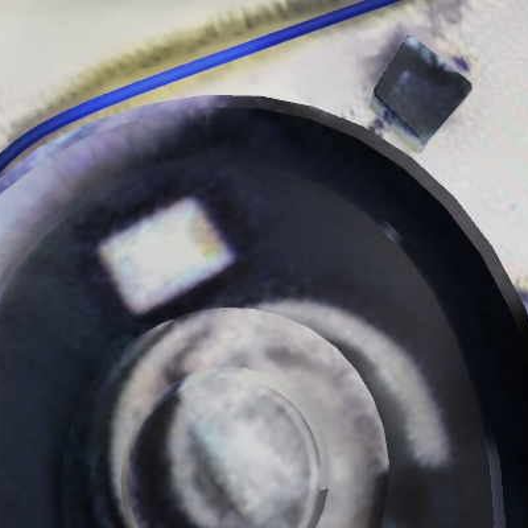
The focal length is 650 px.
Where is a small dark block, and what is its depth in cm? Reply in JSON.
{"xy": [420, 115], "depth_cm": 20.8}
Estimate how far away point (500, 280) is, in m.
0.080
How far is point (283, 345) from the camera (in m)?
0.077
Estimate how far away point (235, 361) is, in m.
0.076
